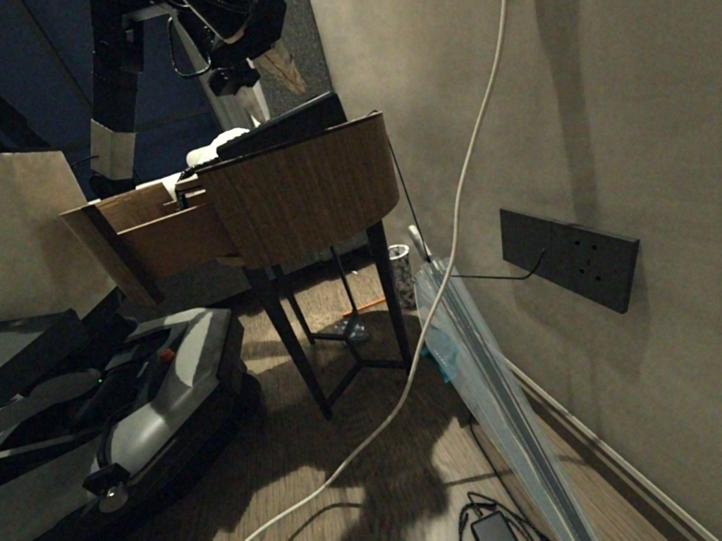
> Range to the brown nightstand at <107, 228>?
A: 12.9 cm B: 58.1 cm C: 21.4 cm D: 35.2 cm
D
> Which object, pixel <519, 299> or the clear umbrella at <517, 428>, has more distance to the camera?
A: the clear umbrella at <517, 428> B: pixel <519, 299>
B
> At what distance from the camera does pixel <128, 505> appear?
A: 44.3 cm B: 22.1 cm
A
